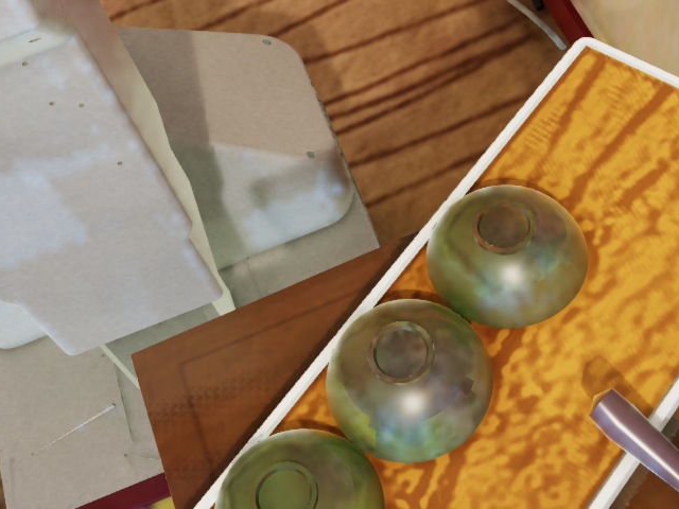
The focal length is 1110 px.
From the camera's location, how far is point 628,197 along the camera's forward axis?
561 mm

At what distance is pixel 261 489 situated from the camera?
494mm

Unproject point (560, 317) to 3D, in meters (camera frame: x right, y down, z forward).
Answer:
(0.107, 0.031, 0.537)

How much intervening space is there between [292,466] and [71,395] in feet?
2.837

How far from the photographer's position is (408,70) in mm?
1753

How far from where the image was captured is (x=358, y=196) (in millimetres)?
1361

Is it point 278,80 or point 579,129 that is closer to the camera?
point 579,129

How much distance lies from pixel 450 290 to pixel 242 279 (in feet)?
2.669

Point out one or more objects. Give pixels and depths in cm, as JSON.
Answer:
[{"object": "green tea cup", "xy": [408, 362], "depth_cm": 50.8}]

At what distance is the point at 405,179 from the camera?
165.5 centimetres

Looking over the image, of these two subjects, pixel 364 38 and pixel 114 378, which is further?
pixel 364 38

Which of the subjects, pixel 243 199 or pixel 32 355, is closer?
pixel 243 199

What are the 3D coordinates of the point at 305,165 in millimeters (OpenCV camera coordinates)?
(-39, -99, 1250)

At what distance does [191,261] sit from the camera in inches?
40.08

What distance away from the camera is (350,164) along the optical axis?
168.7 cm

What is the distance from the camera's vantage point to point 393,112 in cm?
171.9

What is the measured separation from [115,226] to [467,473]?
20.15 inches

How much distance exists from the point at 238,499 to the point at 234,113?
0.803 metres
